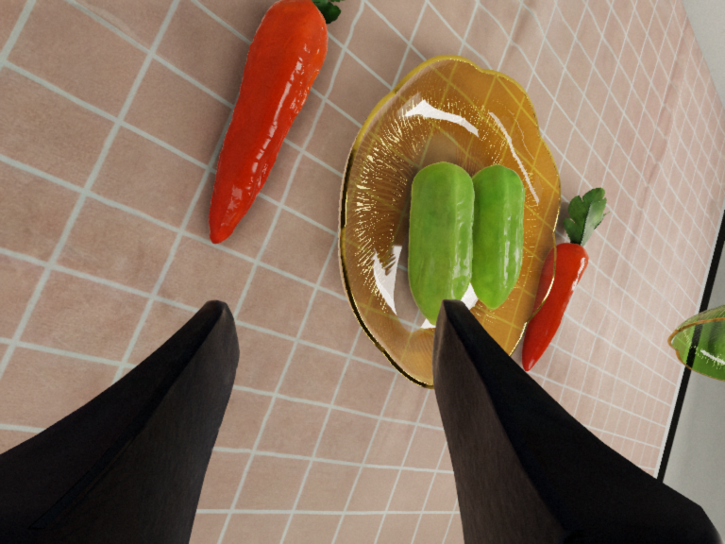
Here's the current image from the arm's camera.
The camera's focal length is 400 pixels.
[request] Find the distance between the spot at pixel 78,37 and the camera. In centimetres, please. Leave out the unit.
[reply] 18.8
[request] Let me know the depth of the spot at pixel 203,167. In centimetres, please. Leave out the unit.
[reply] 22.7
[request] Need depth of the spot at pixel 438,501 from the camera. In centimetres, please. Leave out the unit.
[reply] 38.0
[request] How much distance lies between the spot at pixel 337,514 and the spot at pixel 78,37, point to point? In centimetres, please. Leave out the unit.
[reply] 34.3
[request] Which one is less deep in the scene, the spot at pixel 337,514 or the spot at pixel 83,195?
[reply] spot at pixel 83,195
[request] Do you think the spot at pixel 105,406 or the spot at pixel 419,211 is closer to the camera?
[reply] spot at pixel 105,406
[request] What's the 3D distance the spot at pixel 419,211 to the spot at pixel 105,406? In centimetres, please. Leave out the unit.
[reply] 24.4
